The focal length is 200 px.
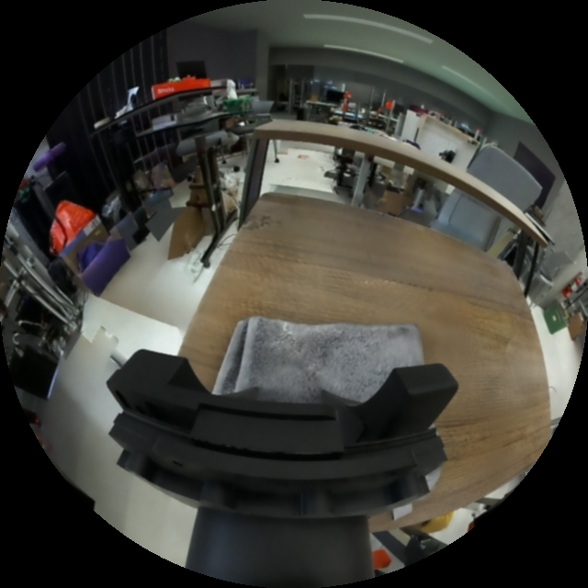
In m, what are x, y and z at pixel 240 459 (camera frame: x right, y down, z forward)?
(-0.009, 0.028, 0.025)

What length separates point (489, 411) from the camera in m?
0.136

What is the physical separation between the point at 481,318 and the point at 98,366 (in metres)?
1.525

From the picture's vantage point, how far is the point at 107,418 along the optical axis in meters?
0.578

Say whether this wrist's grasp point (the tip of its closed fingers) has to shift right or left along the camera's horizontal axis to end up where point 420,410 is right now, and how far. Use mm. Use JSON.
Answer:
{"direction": "right", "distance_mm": 39}

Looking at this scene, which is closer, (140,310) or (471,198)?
(471,198)

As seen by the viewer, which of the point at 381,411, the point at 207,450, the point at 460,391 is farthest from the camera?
the point at 460,391

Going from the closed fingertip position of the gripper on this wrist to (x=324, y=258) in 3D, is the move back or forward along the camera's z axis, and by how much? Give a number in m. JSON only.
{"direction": "forward", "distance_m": 0.101}

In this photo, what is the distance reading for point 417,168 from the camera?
20.3 centimetres

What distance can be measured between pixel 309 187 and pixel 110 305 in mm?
1908

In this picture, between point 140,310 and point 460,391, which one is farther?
point 140,310

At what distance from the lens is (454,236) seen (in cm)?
86.2

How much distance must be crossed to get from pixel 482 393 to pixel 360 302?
20.5 cm

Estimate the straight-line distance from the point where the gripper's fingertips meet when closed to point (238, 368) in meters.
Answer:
0.048

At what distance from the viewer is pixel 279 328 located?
0.165 metres

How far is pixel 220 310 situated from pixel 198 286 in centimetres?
98.0

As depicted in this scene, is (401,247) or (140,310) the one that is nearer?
(401,247)

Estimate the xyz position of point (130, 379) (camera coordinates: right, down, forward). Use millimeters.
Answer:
(-40, 21, 36)

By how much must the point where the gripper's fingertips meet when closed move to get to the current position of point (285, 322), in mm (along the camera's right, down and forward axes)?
(-4, -54, 24)

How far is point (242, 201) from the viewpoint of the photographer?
1.087ft

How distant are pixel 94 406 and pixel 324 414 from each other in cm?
134.9

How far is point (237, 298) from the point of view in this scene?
20.9cm

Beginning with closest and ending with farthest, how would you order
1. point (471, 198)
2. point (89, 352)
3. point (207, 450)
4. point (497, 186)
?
point (207, 450) → point (497, 186) → point (471, 198) → point (89, 352)

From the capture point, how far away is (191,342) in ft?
0.582

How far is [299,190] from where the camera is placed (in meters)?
1.716

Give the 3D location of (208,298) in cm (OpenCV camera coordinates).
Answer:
(-9.3, 0.4, 20.7)

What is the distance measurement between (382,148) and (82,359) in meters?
1.616
